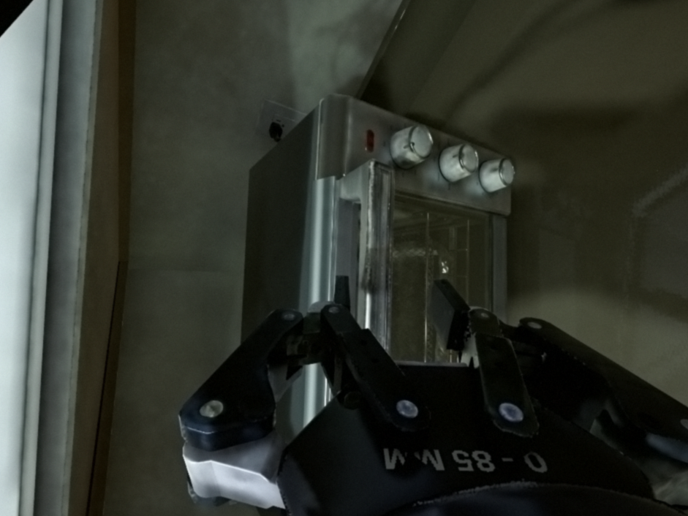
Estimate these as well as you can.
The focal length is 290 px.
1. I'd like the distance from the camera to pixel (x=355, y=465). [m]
0.064 m.
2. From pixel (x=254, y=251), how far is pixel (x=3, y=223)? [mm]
306 mm.
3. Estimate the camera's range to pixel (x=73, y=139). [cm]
12.8 cm.
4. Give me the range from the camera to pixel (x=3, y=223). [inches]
4.1 in.
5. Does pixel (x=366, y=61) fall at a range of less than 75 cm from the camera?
Yes.
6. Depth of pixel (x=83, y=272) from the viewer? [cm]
14.3 cm.
